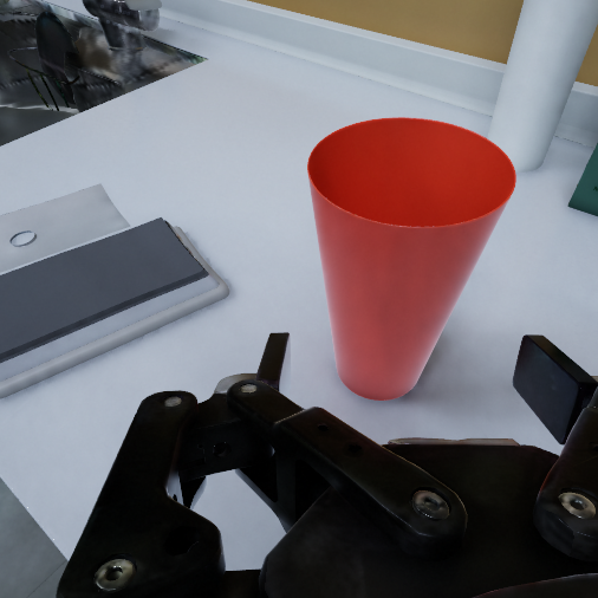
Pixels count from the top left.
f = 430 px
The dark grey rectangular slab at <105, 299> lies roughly 23.9 cm from the fingertips.
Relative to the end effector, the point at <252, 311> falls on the left.
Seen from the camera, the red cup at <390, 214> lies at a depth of 25.0 cm.
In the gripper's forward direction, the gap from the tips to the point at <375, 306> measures 3.8 cm.
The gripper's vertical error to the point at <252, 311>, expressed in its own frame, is 4.8 cm down.
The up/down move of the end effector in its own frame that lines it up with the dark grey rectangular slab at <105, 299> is 3.3 cm down.
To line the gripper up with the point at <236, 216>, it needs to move 10.7 cm to the left.
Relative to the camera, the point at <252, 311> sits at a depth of 33.7 cm.
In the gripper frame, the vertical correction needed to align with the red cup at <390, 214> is 3.3 cm up.
